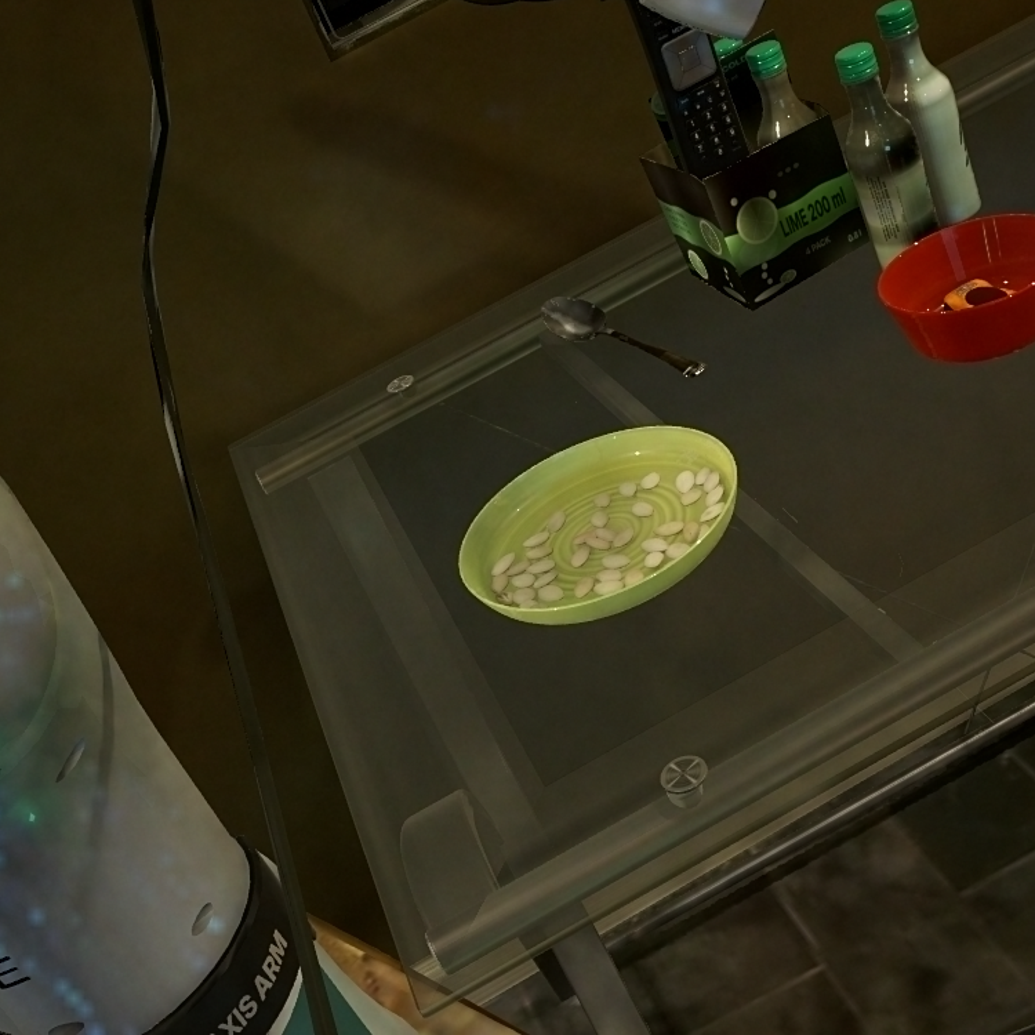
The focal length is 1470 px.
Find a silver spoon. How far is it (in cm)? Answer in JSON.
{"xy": [559, 318], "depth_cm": 119.9}
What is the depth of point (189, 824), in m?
0.524
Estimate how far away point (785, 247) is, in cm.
109.1
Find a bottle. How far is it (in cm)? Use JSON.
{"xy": [904, 204], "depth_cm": 101.5}
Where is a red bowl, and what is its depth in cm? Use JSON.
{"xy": [1017, 319], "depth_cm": 89.4}
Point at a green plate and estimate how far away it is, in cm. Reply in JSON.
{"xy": [560, 472], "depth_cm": 100.2}
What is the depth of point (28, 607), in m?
0.388
